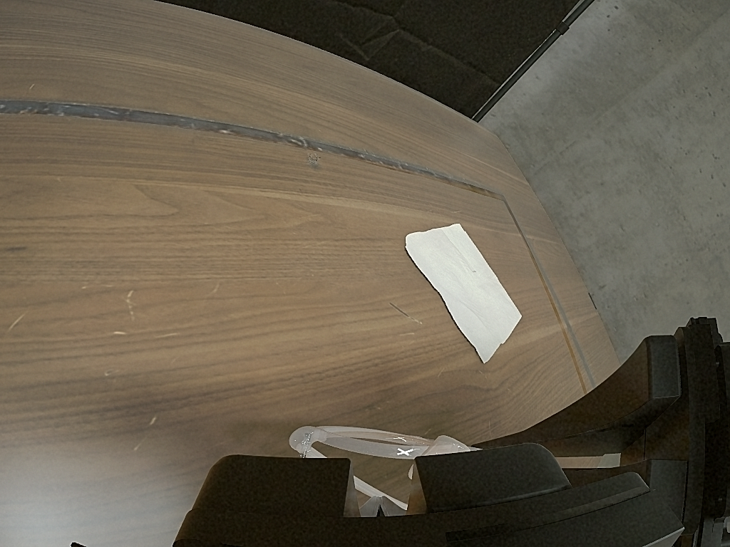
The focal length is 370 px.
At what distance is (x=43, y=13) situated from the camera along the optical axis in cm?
23.0

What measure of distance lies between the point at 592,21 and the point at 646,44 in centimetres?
15.7

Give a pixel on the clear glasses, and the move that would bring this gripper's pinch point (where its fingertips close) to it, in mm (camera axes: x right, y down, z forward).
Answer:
(413, 446), offset (10, -40, -25)

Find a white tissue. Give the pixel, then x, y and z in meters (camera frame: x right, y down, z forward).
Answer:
[485,323], at (0.134, 0.056, 0.399)

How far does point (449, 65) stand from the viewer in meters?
0.695

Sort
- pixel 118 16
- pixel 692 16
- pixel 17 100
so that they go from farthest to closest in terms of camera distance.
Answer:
pixel 692 16, pixel 118 16, pixel 17 100

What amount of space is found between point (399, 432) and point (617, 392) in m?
0.189

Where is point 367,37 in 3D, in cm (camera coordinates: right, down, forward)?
(0.4, -41.3, 56.5)

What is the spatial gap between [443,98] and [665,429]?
0.841m

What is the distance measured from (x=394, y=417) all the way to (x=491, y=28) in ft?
2.444

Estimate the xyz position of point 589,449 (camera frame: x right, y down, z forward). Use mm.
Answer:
(101, 79, 134)

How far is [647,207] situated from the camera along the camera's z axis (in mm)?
615

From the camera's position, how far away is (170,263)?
0.221m

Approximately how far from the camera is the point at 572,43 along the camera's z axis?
70.5 centimetres

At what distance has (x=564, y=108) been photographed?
0.743m

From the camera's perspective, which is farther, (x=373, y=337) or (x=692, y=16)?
(x=692, y=16)

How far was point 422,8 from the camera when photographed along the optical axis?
1.777ft

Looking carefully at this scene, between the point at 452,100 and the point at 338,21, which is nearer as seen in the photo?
the point at 338,21

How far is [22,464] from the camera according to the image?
111 mm
